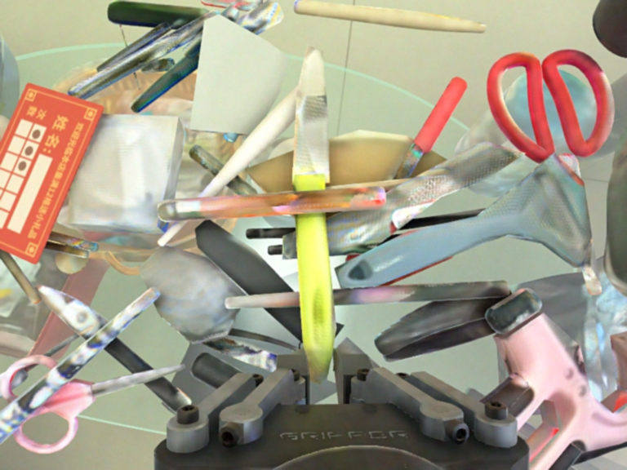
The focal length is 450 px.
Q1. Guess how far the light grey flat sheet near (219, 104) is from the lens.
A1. 265 mm

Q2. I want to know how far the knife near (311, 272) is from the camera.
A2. 228 mm

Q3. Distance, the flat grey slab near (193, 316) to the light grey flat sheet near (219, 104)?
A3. 122 mm

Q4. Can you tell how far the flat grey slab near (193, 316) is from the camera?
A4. 241 mm

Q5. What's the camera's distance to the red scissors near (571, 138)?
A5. 276 mm

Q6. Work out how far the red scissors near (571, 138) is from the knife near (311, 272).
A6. 182 mm

